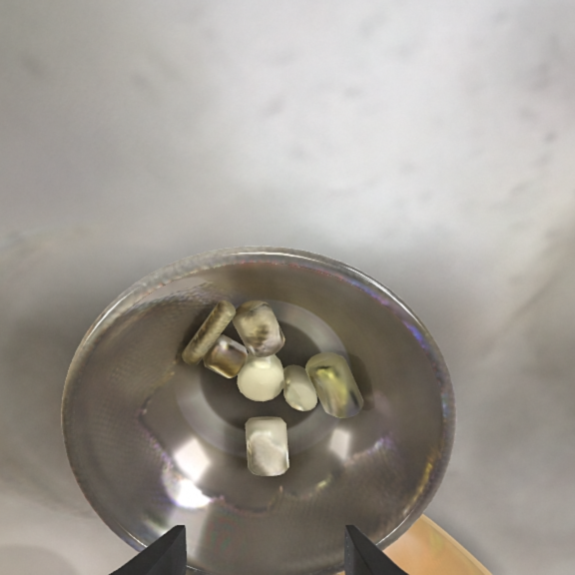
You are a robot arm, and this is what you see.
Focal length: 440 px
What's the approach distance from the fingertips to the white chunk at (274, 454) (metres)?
About 0.069 m.
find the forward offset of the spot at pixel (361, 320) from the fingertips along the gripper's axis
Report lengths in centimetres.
About 5.6 cm.
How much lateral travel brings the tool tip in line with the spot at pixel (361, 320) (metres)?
0.037 m to the right.
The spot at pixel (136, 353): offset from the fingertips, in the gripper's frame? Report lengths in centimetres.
5.5 cm to the left; 4.2 cm up; 5.4 cm forward.
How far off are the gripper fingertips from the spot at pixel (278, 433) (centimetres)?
About 7.2 cm.
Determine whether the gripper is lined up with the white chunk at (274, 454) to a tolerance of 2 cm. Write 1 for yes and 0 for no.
1
